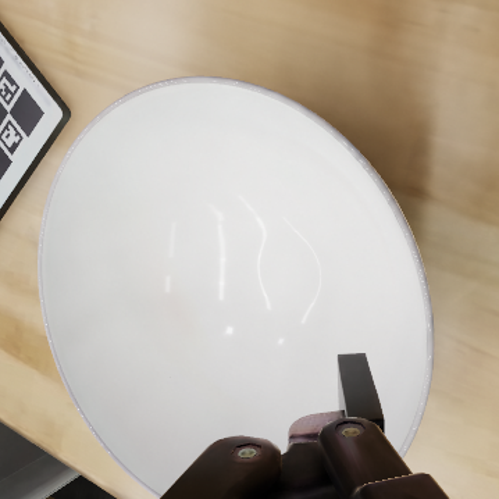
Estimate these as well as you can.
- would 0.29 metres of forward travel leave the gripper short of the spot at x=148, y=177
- no
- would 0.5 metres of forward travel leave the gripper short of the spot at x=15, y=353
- no
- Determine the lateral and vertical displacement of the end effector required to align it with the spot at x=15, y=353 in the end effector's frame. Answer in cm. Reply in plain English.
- Aligning the claw with the spot at x=15, y=353 in the gripper's frame takes 21.8 centimetres to the left and 8.5 centimetres down.
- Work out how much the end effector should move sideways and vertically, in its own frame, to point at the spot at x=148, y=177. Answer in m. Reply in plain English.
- In gripper coordinates, pointing the fingers straight at the spot at x=148, y=177 calls for a shift of 0.103 metres to the left and 0.039 metres up.
